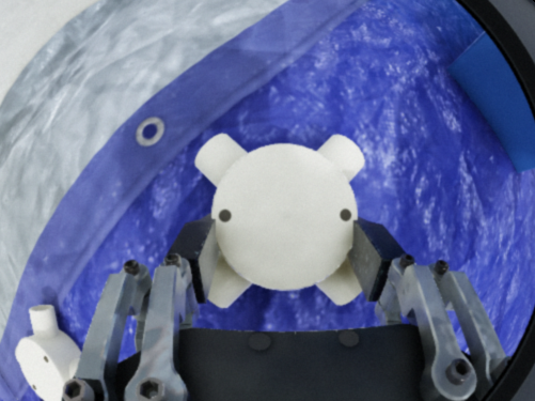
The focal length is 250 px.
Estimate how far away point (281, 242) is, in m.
0.105
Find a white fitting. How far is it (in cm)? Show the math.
Position in the image: (281, 230)
Edges: (280, 144), (280, 290)
Apparent size = 290 - 144 = 146 px
Actual size ≈ 6.5 cm
Distance from the camera = focal length * actual size / apparent size = 250 * 6.5 / 146 = 11.1 cm
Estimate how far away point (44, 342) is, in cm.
12.7
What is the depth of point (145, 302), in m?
0.068
